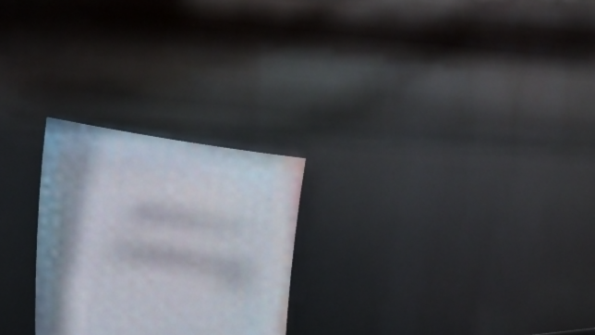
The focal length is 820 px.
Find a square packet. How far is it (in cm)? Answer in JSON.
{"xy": [175, 233], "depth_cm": 15.6}
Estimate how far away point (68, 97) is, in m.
0.16
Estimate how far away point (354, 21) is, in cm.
15.9
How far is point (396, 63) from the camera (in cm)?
16.0
